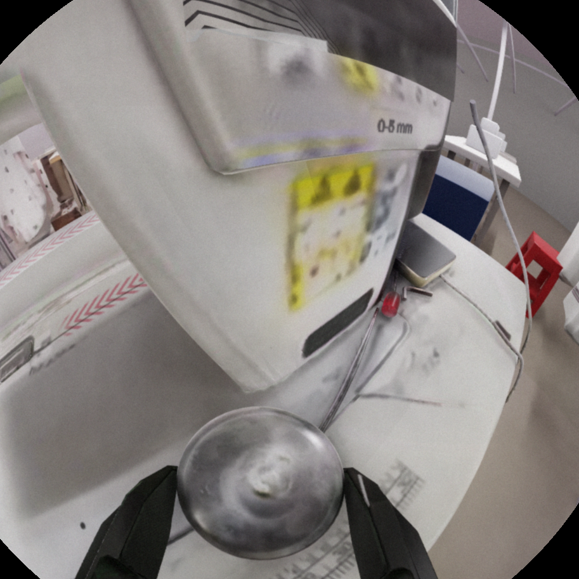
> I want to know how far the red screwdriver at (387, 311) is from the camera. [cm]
17.0
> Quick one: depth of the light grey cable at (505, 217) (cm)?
13.2
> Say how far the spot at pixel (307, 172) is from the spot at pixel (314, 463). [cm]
9.9
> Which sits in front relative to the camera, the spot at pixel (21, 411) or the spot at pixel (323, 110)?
spot at pixel (323, 110)
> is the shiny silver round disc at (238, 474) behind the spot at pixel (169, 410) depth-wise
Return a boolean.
False
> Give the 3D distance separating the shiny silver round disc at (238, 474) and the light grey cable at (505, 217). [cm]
22.4
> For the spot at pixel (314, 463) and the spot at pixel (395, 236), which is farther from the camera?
spot at pixel (395, 236)
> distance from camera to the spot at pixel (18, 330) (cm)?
14.2
